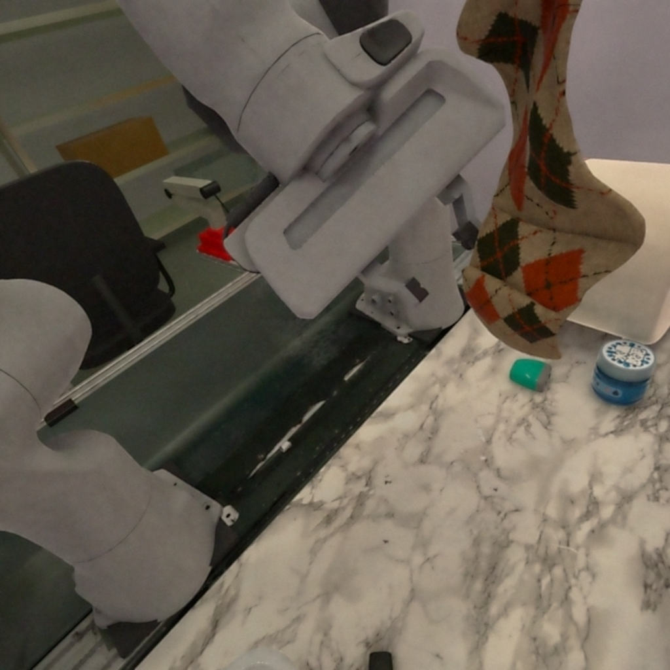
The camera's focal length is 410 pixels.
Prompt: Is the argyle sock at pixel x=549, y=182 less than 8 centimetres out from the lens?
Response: No.

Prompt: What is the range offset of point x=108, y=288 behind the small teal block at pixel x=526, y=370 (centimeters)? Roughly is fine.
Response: 89 centimetres.

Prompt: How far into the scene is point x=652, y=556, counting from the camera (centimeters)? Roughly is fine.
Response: 43 centimetres.

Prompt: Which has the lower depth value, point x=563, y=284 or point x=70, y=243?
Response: Point x=563, y=284.

